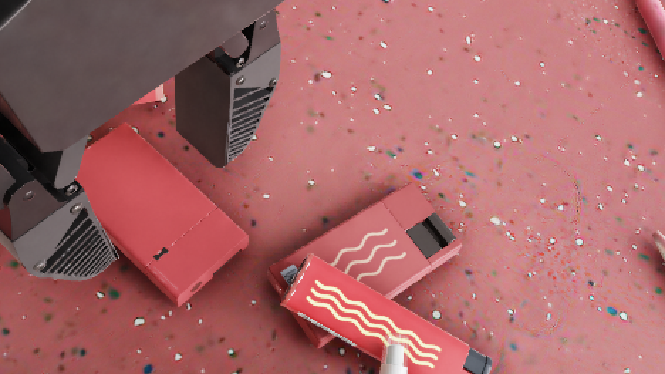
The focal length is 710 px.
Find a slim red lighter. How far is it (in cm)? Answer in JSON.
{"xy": [323, 307], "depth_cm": 24.5}
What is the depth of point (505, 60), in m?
0.35
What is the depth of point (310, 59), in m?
0.33
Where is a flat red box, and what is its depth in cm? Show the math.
Position in the image: (131, 184)
Edges: (118, 248), (185, 177)
Size in the image = sqrt((185 - 118)^2 + (248 - 177)^2) = 98 px
Real size: about 3.5 cm
Distance from the camera = focal length * real size / size in the image = 710 * 3.5 / 98 = 25.4 cm
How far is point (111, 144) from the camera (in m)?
0.27
